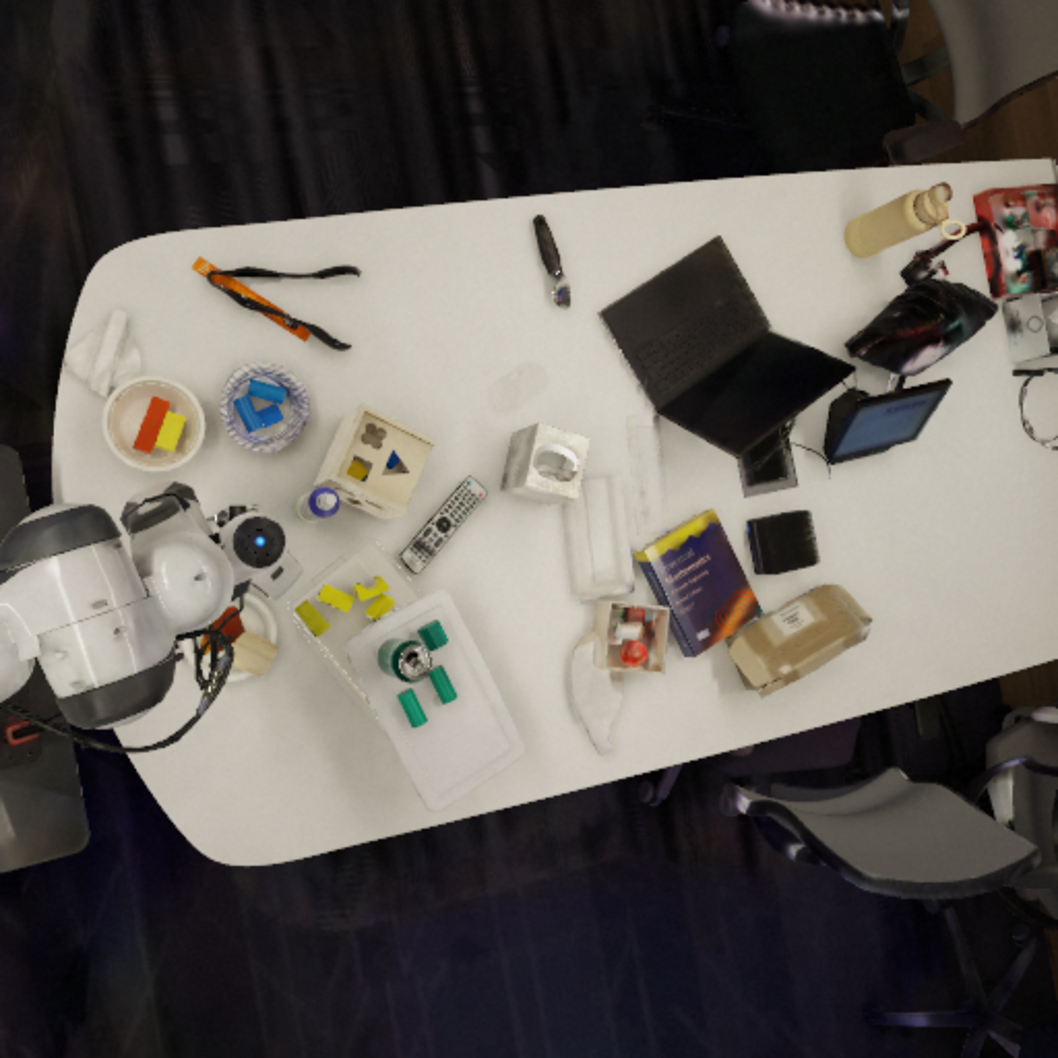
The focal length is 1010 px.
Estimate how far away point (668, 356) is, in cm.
204.0
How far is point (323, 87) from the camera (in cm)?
258.5
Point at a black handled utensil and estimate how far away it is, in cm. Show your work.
Pixel: (540, 222)
Edge pixels: (538, 215), (566, 309)
Size in pixels = sqrt((566 - 538)^2 + (309 - 215)^2) = 98 px
Actual size: about 18.8 cm
Depth = focal length * actual size / size in pixels = 1010 * 18.8 / 98 = 193.8 cm
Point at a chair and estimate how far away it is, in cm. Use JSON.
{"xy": [951, 837], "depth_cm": 211.1}
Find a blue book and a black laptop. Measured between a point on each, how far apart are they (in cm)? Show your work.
Blue book: pixel (718, 596), depth: about 201.7 cm
Black laptop: pixel (691, 348), depth: about 206.2 cm
Offset in the image plane: about 50.5 cm
Depth offset = 206.2 - 201.7 = 4.5 cm
Total distance = sqrt(offset in the image plane^2 + depth offset^2) = sqrt(50.5^2 + 4.5^2) = 50.7 cm
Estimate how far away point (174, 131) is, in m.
2.440
